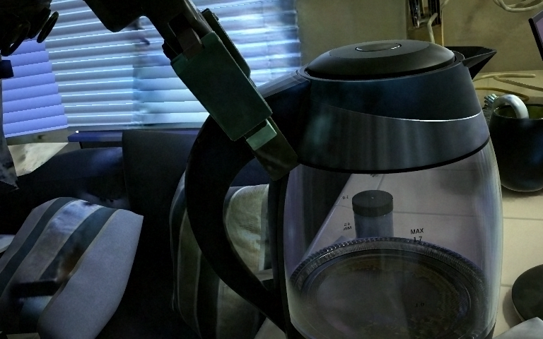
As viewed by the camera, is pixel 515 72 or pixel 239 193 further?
pixel 515 72

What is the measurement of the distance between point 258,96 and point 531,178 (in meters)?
0.549

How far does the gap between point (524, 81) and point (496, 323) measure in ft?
3.121

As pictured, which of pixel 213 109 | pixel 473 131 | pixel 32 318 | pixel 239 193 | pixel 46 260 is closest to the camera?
pixel 213 109

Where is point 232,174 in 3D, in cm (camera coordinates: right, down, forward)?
(-2.5, 0.3, 32.6)

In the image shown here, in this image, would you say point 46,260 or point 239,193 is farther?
point 46,260

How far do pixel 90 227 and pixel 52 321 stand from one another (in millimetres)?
276

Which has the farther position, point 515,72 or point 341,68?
point 515,72

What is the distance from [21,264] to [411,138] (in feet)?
4.467

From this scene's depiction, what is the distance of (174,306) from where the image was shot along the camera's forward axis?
1.317 metres

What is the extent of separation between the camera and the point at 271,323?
1.673ft

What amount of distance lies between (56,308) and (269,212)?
1123 millimetres

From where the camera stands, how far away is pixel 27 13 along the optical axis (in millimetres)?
286

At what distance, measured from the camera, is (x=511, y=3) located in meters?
1.306

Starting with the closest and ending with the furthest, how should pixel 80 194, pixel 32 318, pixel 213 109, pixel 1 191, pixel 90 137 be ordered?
pixel 213 109
pixel 32 318
pixel 1 191
pixel 80 194
pixel 90 137

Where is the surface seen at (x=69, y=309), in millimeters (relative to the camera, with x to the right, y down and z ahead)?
(-508, 353, 1279)

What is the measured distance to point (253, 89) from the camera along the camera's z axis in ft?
0.865

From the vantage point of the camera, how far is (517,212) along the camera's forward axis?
662 mm

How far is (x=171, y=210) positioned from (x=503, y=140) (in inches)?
33.24

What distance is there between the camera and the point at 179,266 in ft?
4.035

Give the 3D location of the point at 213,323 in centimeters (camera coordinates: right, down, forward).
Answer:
(-12.8, 34.2, 113.0)

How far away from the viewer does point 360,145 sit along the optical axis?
28.5 centimetres

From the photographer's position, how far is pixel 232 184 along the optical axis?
56.53 inches
